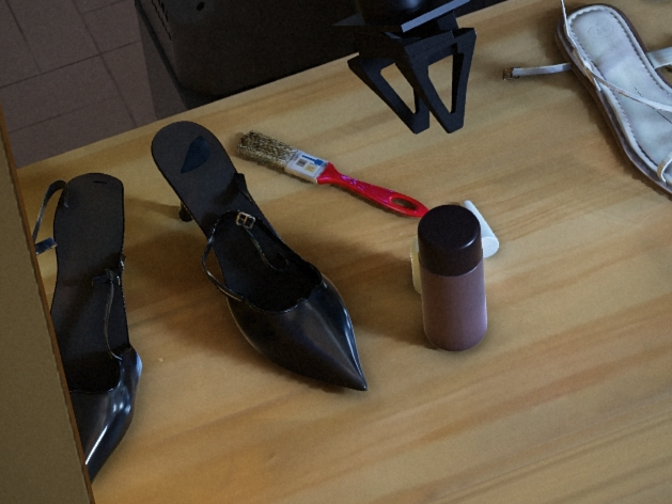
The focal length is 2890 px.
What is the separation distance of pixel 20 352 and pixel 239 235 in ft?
3.244

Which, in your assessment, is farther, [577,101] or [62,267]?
[577,101]

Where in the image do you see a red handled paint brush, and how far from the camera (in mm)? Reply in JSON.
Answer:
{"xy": [281, 160], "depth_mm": 2388}

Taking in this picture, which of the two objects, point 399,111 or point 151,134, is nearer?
point 399,111

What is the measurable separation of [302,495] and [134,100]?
1436mm

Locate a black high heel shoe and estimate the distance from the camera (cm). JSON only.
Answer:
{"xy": [325, 343], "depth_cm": 222.7}

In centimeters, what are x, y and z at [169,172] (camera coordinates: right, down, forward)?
(-13.2, -6.3, 229.1)

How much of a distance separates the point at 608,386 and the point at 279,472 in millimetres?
262

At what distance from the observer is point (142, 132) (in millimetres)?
2430

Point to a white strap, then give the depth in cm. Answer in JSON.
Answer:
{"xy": [669, 157], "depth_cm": 233.4}

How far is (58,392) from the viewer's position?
52.77 inches

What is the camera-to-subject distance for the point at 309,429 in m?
2.214

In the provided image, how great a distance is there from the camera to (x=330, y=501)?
2.169 m

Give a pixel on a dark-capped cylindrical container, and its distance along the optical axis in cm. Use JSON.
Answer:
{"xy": [452, 304], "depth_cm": 220.7}

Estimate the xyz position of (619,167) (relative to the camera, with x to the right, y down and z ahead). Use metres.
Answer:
(0.232, -0.069, 2.365)

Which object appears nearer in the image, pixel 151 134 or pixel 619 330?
pixel 619 330

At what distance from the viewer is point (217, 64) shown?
10.358 feet

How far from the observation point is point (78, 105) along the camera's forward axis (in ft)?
11.635

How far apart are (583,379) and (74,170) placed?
478mm

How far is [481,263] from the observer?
86.35 inches

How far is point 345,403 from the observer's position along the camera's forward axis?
7.310 feet
